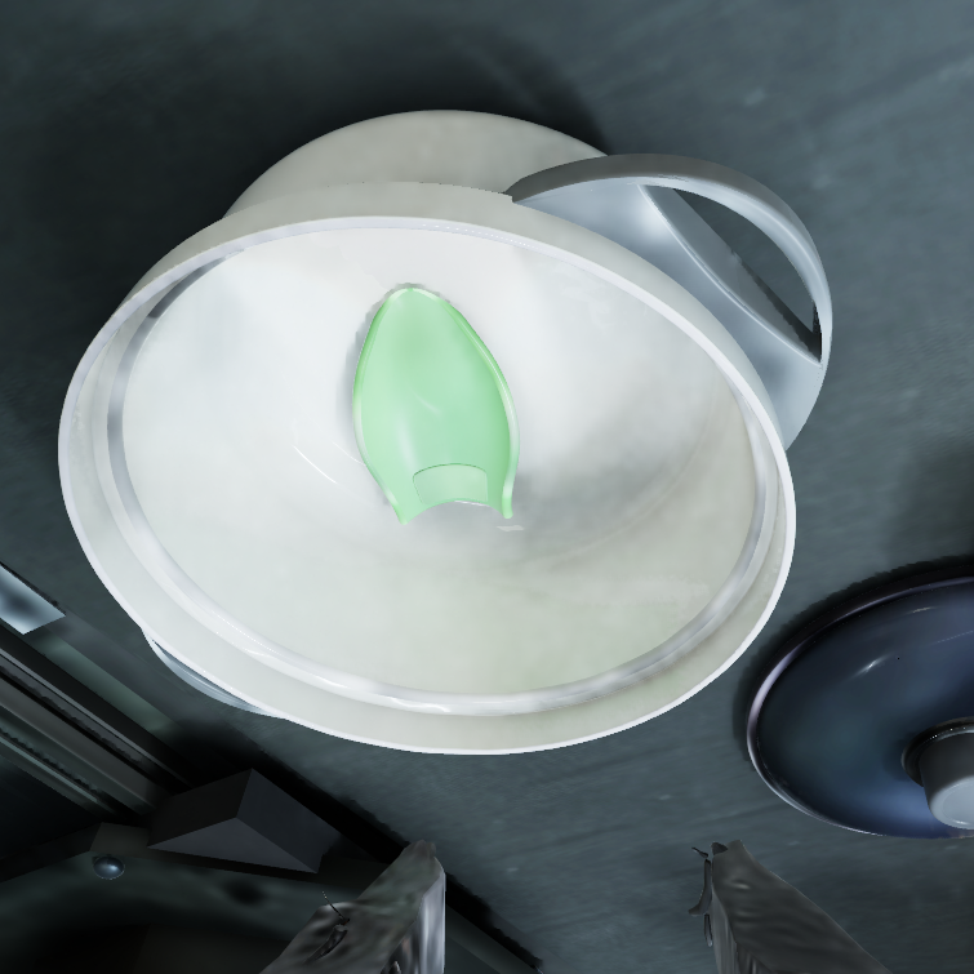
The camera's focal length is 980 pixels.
Question: left or right of the gripper, the white round container @ (x=475, y=648)?
Answer: left

Question: you're the gripper. is the dark blue pot lid @ (x=823, y=723) less than 9 centimetres from your fingertips?
Answer: nope

Question: side-to-side offset of the surface at (x=401, y=374) from fingertips
No need to be exact. Write numbers in words.
Answer: left four centimetres

Question: Am I to the right of the surface at (x=17, y=858), meaning I should slide left?
Answer: yep

